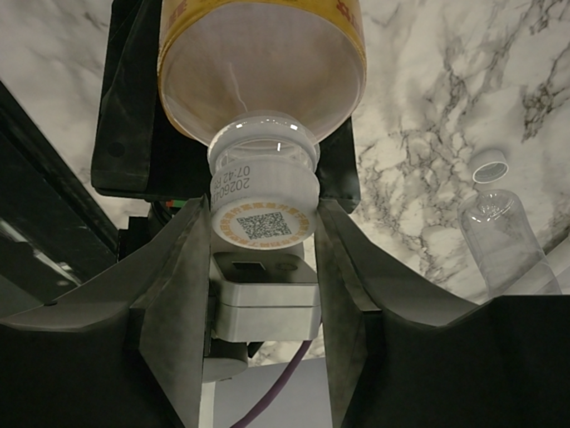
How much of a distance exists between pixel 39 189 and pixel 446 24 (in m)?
0.34

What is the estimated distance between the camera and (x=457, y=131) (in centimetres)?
42.7

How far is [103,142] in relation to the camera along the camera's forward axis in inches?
8.01

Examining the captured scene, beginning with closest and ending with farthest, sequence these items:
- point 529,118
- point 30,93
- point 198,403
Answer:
point 198,403
point 30,93
point 529,118

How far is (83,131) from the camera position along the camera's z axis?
1.258 ft

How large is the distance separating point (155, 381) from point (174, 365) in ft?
0.04

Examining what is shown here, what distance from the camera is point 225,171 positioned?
0.14 metres

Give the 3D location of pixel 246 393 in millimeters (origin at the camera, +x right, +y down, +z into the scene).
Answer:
(-73, 337, 976)

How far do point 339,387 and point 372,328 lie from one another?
0.126ft

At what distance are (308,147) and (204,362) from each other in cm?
16.5

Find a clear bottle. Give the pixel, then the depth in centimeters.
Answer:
(496, 212), 49.4 centimeters

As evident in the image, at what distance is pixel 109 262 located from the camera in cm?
54.7

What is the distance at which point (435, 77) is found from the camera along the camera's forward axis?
0.37 meters

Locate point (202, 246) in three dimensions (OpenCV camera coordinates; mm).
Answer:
(-21, 8, 135)

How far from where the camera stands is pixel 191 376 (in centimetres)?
11.4

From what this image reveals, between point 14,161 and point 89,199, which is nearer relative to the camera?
point 14,161

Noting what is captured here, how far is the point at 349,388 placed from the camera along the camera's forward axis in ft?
0.30

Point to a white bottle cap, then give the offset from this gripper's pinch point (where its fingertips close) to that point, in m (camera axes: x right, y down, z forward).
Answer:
(262, 185), offset (0.000, -0.001, -0.012)

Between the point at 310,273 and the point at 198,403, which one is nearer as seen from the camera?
the point at 198,403
